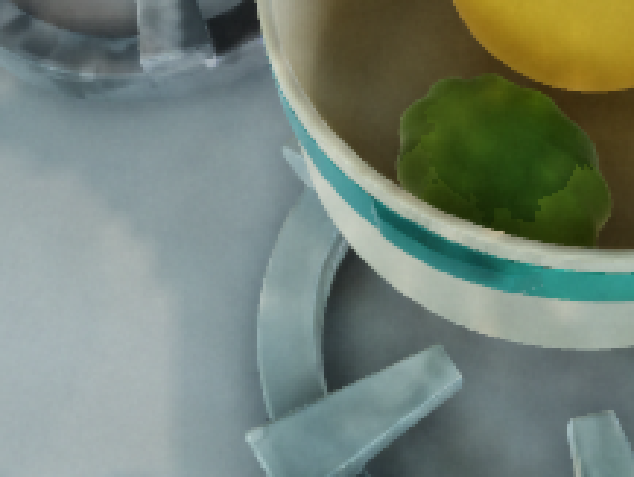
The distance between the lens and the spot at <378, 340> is 10.5 in.
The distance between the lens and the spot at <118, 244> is 11.2 in.
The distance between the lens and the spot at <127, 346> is 10.7 in.
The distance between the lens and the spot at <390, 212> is 7.4 in.
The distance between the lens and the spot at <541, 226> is 8.1 in.
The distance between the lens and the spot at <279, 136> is 11.5 in.
